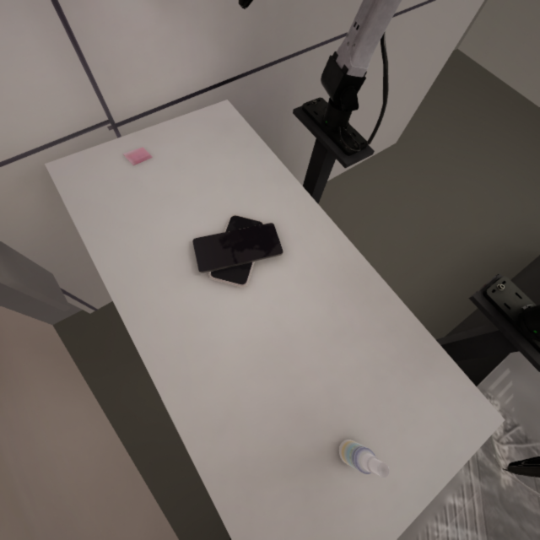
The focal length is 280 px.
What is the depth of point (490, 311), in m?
0.55
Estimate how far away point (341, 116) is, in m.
0.67
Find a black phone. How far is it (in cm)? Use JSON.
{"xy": [207, 257], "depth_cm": 53.0}
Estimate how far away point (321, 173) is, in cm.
82.8
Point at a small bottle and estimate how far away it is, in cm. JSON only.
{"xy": [350, 454], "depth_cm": 39.1}
